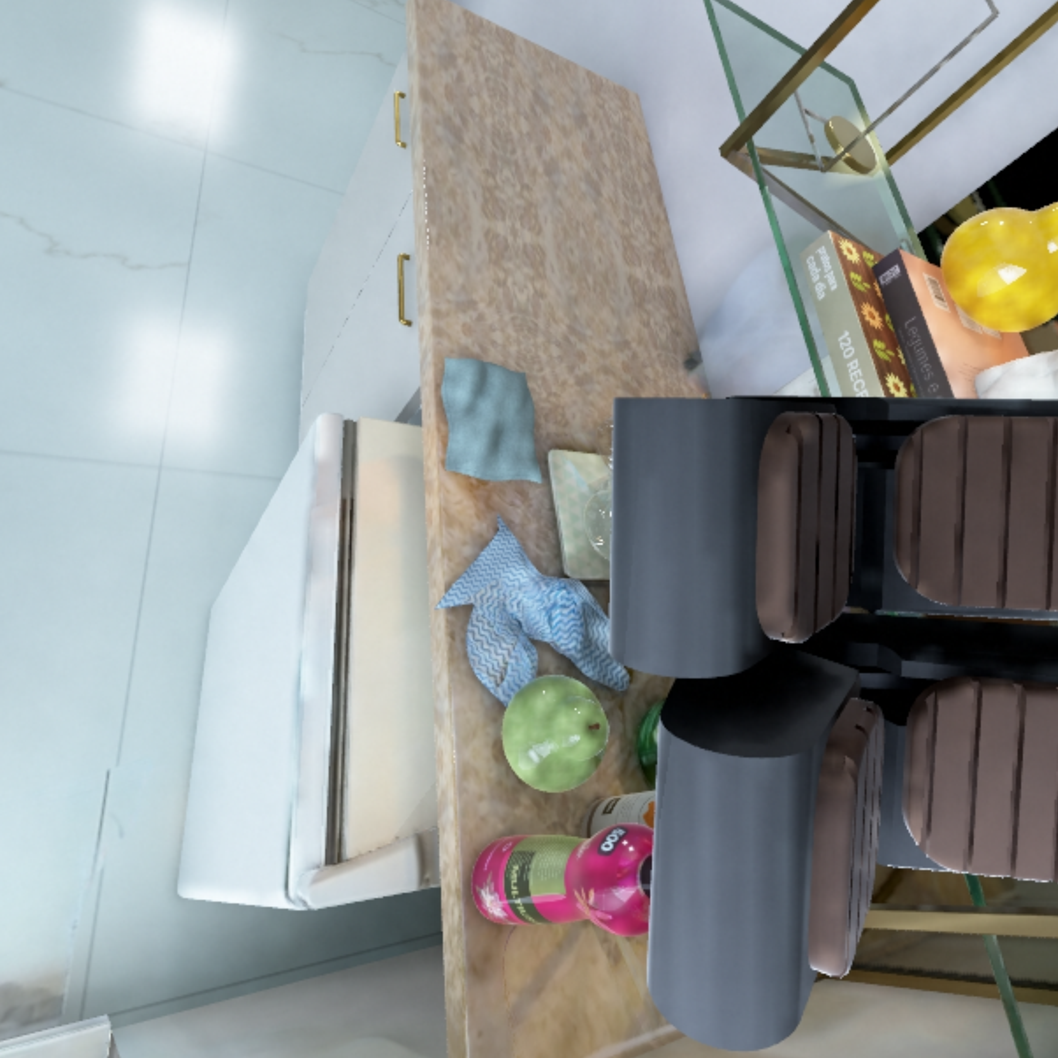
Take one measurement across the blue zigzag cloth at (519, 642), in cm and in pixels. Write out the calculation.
True size ≈ 14.8 cm
Endpoints: (481, 681), (581, 581)
Size in the image = √((581 - 481)² + (681 - 581)²) = 141 px
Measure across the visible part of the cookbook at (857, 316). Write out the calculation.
True size ≈ 5.1 cm
Endpoints: (820, 325), (885, 310)
Size in the image = √((885 - 820)² + (325 - 310)²) = 67 px
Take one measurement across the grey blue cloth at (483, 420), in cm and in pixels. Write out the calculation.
True size ≈ 10.2 cm
Endpoints: (448, 422), (534, 418)
Size in the image = √((534 - 448)² + (422 - 418)²) = 86 px
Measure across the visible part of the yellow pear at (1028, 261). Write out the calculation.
True size ≈ 8.7 cm
Endpoints: (1022, 209), (1036, 326)
Size in the image = √((1036 - 1022)² + (326 - 209)²) = 118 px
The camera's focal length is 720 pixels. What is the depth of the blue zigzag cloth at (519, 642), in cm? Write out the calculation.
Distance from the camera = focal length · true size / size in the image = 720 · 14.8 / 141 = 75.6 cm
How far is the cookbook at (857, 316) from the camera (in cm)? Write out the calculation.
Distance from the camera = focal length · true size / size in the image = 720 · 5.1 / 67 = 54.8 cm
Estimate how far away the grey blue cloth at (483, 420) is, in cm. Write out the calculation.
Distance from the camera = focal length · true size / size in the image = 720 · 10.2 / 86 = 85.4 cm
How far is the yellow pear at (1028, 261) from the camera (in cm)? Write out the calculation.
Distance from the camera = focal length · true size / size in the image = 720 · 8.7 / 118 = 53.1 cm
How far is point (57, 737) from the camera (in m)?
1.153
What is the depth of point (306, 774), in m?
0.635
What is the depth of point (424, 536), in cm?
79.9
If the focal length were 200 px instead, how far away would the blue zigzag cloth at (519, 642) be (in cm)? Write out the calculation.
Distance from the camera = focal length · true size / size in the image = 200 · 14.8 / 141 = 21.0 cm
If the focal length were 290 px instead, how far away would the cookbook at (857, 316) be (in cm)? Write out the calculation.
Distance from the camera = focal length · true size / size in the image = 290 · 5.1 / 67 = 22.1 cm
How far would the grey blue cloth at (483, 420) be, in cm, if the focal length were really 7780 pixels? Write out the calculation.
Distance from the camera = focal length · true size / size in the image = 7780 · 10.2 / 86 = 922.7 cm
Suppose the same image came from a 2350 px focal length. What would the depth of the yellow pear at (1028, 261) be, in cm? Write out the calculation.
Distance from the camera = focal length · true size / size in the image = 2350 · 8.7 / 118 = 173.3 cm
